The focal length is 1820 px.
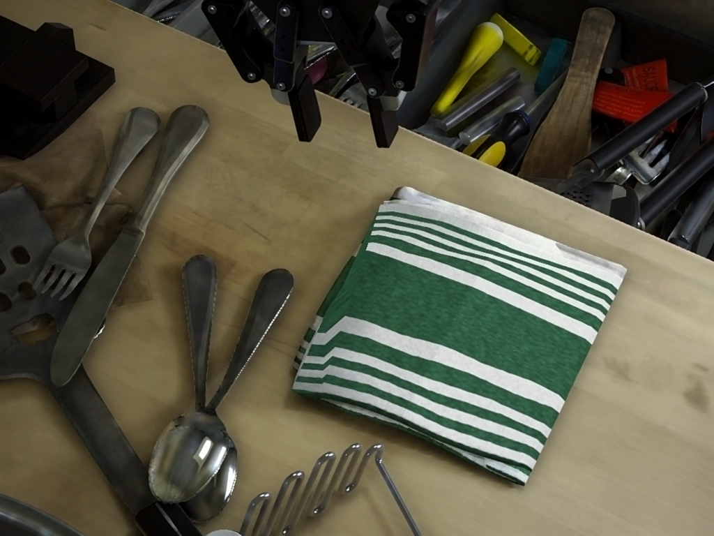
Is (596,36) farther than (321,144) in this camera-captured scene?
Yes

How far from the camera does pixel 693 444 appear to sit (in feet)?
3.607

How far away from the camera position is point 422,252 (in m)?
1.170

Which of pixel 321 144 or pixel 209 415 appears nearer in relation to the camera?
pixel 209 415

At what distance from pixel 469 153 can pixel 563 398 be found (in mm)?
374

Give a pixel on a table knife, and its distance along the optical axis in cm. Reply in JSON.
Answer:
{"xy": [80, 329], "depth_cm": 113.0}

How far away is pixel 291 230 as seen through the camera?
1.197 m

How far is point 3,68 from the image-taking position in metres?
1.220

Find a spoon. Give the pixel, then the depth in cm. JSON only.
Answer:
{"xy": [194, 449], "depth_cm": 105.4}

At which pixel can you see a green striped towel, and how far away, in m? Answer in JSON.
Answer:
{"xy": [473, 335], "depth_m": 1.130}

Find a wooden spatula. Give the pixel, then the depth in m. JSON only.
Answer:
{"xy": [556, 161], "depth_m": 1.444}

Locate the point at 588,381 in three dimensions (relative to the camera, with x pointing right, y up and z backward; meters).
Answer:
(0.143, -0.070, -1.127)

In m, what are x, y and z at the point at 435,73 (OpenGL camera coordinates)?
(0.065, 0.162, -1.520)

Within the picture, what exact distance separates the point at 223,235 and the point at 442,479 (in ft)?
0.757

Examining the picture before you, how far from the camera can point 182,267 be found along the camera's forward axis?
46.26 inches

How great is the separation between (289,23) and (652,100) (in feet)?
1.806

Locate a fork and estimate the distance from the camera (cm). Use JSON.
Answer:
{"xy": [133, 138], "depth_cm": 123.0}

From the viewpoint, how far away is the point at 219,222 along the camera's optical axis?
3.936ft

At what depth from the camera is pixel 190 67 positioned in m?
1.289

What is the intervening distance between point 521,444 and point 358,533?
0.113m

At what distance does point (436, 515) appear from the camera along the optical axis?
1064mm

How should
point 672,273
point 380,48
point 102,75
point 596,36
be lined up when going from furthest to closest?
point 596,36
point 102,75
point 672,273
point 380,48
